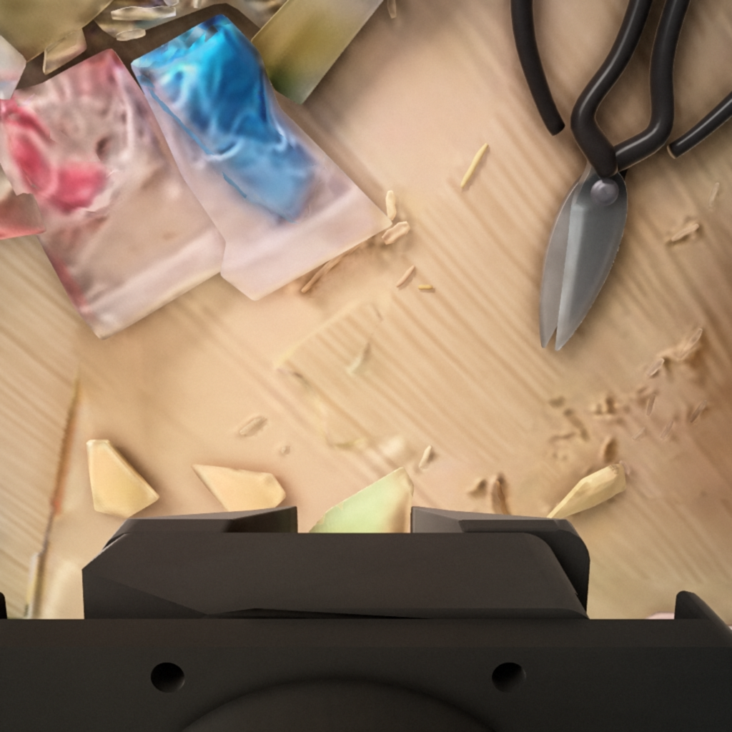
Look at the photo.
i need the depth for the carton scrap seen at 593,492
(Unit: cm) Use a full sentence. The camera is separated from the carton scrap seen at 593,492 by 25.4 cm.
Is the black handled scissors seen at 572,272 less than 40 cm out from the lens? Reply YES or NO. YES
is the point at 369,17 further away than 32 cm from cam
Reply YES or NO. NO
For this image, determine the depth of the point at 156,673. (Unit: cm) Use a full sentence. Judging by eye, the point at 156,673 is 8.1 cm from the camera.
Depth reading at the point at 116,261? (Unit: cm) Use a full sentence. The point at 116,261 lies at roughly 21.8 cm from the camera.
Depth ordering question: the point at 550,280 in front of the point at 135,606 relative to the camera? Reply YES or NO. NO
